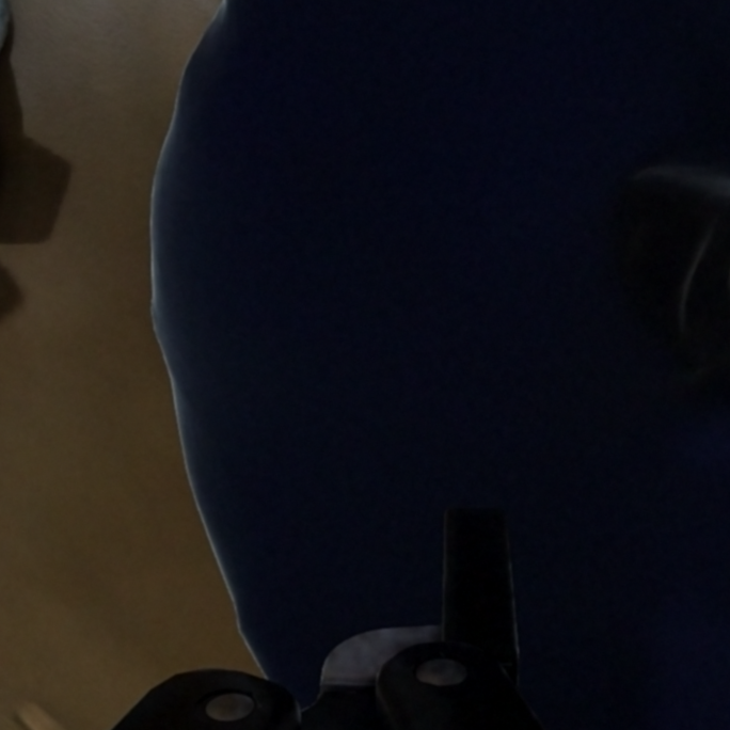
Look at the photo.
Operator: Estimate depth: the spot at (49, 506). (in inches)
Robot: Approx. 19.0 in
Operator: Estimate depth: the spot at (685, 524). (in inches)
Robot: Approx. 13.1 in
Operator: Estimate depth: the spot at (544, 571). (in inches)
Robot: Approx. 13.6 in
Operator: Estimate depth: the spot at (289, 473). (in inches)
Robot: Approx. 13.7 in
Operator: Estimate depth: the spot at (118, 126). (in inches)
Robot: Approx. 14.7 in
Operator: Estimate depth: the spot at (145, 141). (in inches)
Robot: Approx. 14.7 in
